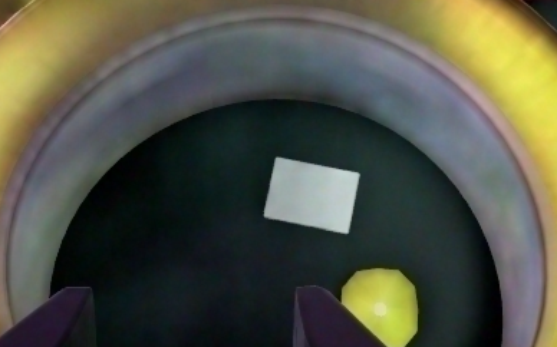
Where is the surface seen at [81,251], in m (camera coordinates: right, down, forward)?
(-0.034, 0.014, 0.227)

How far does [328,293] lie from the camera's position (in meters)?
0.123

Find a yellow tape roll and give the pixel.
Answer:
(12, 212)

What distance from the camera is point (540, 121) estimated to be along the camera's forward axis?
0.626 feet

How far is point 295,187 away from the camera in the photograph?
22.6cm

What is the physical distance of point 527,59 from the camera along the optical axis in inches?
7.60

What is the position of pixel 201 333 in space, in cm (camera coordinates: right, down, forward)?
(-1.3, 2.7, 22.3)

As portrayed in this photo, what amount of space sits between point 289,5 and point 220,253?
5.2cm

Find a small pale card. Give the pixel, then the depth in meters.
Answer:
(302, 189), 0.226 meters

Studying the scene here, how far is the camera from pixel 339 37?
19.9cm

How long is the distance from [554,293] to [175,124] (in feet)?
0.257

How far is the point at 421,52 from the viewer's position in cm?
19.3

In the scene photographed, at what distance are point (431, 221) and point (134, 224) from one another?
0.169 feet

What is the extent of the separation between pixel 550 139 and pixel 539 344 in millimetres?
30

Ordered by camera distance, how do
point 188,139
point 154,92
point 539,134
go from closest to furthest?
1. point 539,134
2. point 154,92
3. point 188,139

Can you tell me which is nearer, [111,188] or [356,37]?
[356,37]

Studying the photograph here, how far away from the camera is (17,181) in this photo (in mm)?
188

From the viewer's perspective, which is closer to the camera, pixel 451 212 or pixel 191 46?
pixel 191 46

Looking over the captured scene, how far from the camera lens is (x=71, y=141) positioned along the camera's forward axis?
201 millimetres
